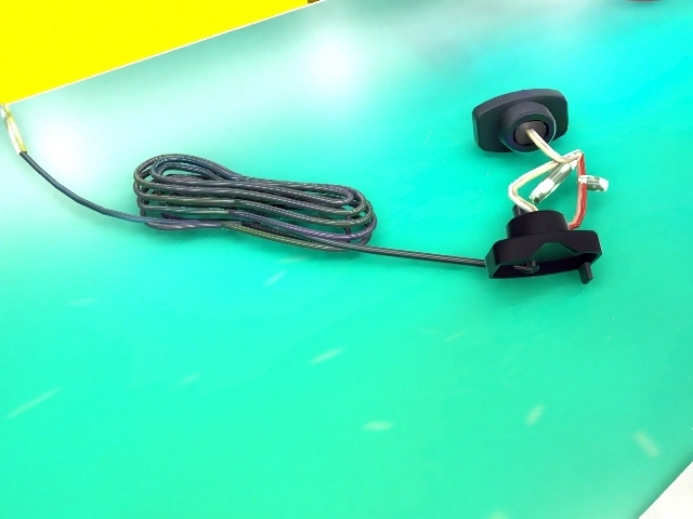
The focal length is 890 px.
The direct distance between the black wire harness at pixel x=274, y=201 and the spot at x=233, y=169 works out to 6.0 centimeters.
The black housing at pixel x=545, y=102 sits 47.3 centimeters from the camera.
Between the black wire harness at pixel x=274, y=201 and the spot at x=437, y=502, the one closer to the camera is the spot at x=437, y=502.
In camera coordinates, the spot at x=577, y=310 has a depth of 41.0 centimeters.
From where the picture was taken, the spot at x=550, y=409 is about 37.5 centimeters away.
